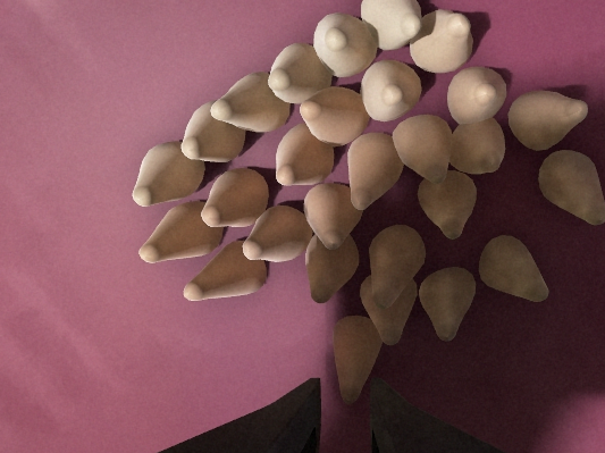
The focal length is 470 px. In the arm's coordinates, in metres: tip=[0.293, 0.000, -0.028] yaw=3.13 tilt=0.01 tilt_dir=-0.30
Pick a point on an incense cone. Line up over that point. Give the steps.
Incense cone: pixel (356, 363)
Where the gripper would land: (349, 342)
Offset right in the image ~ 0.003 m
Offset up in the image ~ 0.005 m (measured parallel to the ground, though from here the point appears below the landing spot)
Image right, in the arm's axes = (cos(yaw), sin(yaw)) = (cos(3.13), sin(3.13)) = (-1.000, 0.012)
Image up, in the arm's axes = (-sin(yaw), cos(yaw)) = (-0.012, -1.000)
Move = offset right * image right + offset up * image up = 0.003 * (-1.000, 0.012) + 0.005 * (-0.012, -1.000) = (-0.003, -0.005) m
Goal = tip + move = (0.293, 0.000) + (-0.003, -0.005) = (0.290, -0.005) m
Distance to move = sqrt((-0.003)**2 + (-0.005)**2) = 0.006 m
Lined up to begin with (within 0.02 m)? 0.006 < 0.02, so yes
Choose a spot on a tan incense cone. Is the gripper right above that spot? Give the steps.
Tan incense cone: pixel (388, 253)
Where the gripper would land: (349, 342)
Offset right in the image ~ 0.013 m
Offset up in the image ~ 0.038 m
Image right, in the arm's axes = (cos(yaw), sin(yaw)) = (cos(3.13), sin(3.13)) = (-1.000, 0.012)
Image up, in the arm's axes = (-sin(yaw), cos(yaw)) = (-0.012, -1.000)
Move = offset right * image right + offset up * image up = 0.013 * (-1.000, 0.012) + 0.038 * (-0.012, -1.000) = (-0.013, -0.038) m
Goal = tip + move = (0.293, 0.000) + (-0.013, -0.038) = (0.280, -0.038) m
Distance to move = sqrt((-0.013)**2 + (-0.038)**2) = 0.040 m
Lined up (within 0.02 m)? 0.040 >= 0.02, so no
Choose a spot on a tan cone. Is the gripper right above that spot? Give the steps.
Tan cone: pixel (188, 232)
Where the gripper would land: (349, 342)
Offset right in the image ~ -0.047 m
Offset up in the image ~ 0.045 m
Image right, in the arm's axes = (cos(yaw), sin(yaw)) = (cos(3.13), sin(3.13)) = (-1.000, 0.012)
Image up, in the arm's axes = (-sin(yaw), cos(yaw)) = (-0.012, -1.000)
Move = offset right * image right + offset up * image up = -0.047 * (-1.000, 0.012) + 0.045 * (-0.012, -1.000) = (0.046, -0.046) m
Goal = tip + move = (0.293, 0.000) + (0.046, -0.046) = (0.339, -0.046) m
Distance to move = sqrt(0.046**2 + (-0.046)**2) = 0.065 m
Lined up (within 0.02 m)? 0.065 >= 0.02, so no
